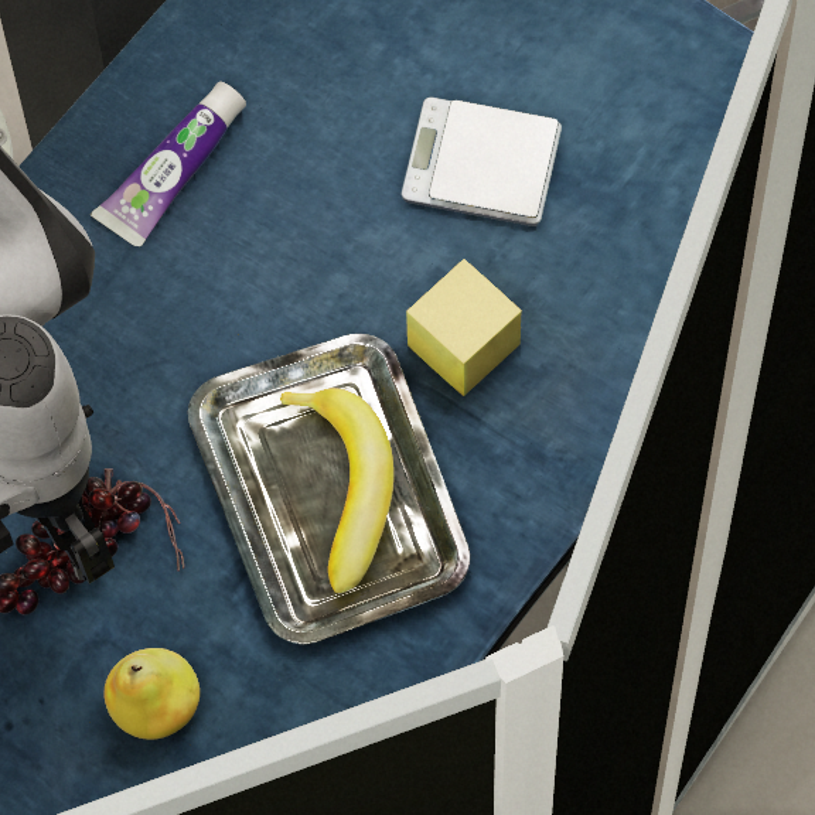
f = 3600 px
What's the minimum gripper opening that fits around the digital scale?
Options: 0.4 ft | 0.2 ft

0.4 ft

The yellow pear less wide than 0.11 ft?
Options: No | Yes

No

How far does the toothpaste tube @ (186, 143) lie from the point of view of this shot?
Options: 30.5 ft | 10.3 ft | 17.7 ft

10.3 ft

